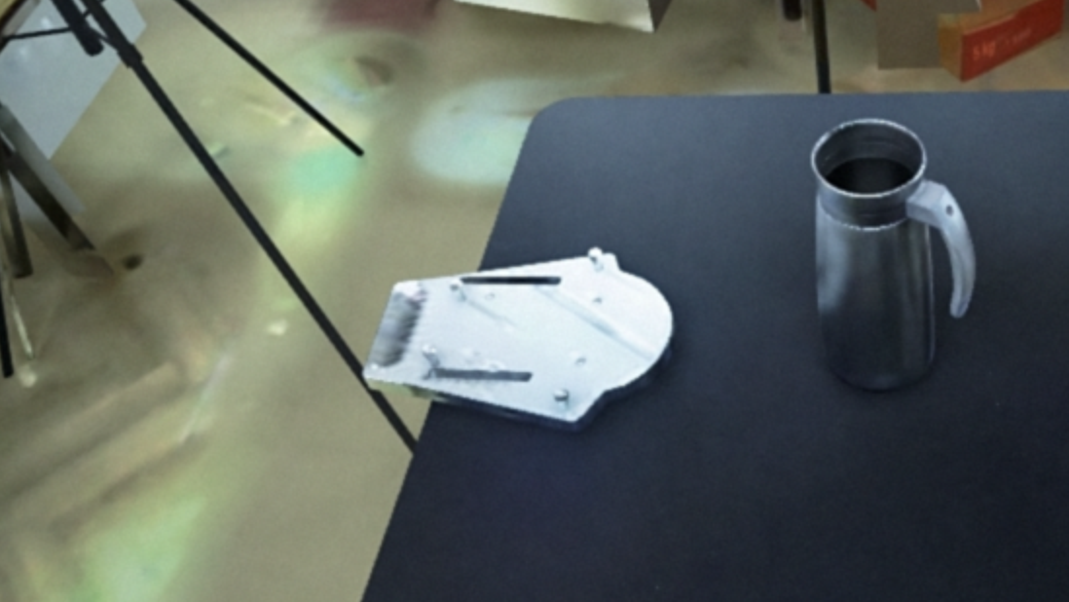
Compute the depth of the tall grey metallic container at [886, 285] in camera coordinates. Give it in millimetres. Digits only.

887

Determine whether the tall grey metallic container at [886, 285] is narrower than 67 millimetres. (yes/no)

No

